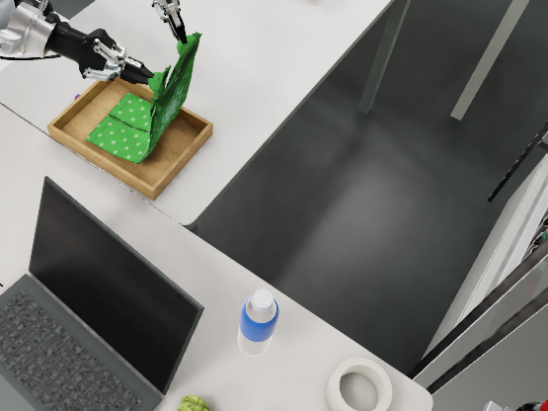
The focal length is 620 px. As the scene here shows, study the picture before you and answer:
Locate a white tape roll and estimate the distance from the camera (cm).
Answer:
(337, 405), 106.3 cm

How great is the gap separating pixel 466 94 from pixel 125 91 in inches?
56.17

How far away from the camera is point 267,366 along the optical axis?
3.691 ft

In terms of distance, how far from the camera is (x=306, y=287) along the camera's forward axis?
6.646 feet

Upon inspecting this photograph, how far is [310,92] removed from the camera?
147.4 cm

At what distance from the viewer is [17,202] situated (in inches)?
48.66

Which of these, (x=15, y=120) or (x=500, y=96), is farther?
(x=500, y=96)

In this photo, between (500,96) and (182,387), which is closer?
(182,387)

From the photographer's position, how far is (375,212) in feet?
7.21

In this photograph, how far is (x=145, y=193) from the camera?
1.26 meters

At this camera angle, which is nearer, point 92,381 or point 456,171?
point 92,381

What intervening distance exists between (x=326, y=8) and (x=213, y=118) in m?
0.48

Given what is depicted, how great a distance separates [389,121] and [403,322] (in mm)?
813

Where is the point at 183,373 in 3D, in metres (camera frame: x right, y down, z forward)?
(-0.160, 0.296, 1.102)

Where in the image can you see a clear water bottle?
(254, 343)

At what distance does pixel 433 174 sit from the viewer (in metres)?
2.31

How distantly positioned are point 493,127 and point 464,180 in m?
0.30

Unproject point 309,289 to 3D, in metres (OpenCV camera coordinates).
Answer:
(0.114, 0.271, 2.023)

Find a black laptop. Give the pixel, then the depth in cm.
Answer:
(2, 382), 104.7 cm

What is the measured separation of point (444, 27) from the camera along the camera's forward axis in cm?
271.9
